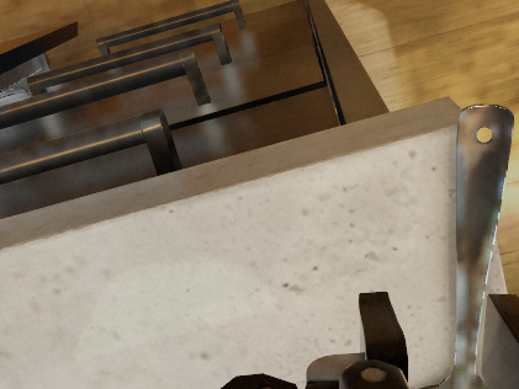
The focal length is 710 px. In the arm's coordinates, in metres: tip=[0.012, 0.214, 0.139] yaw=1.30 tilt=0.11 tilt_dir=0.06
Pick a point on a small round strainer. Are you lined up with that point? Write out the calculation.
Small round strainer: at (480, 203)
Going straight down, the gripper lands at: (396, 224)
Offset right in the image ≈ 0.026 m
Offset up in the image ≈ 0.008 m
Image right, in the arm's axes = (cos(yaw), sin(yaw)) = (cos(1.30), sin(1.30)) = (0.267, 0.964)
Image up, in the arm's axes = (-sin(yaw), cos(yaw)) = (-0.964, 0.267)
Move = offset right * image right + offset up * image up = 0.026 * (0.267, 0.964) + 0.008 * (-0.964, 0.267) = (-0.001, 0.027) m
Goal = tip + move = (0.012, 0.214) + (-0.001, 0.027) = (0.011, 0.241) m
Distance to move = sqrt((-0.001)^2 + 0.027^2) = 0.027 m
Lined up (within 0.02 m)? 0.027 >= 0.02, so no
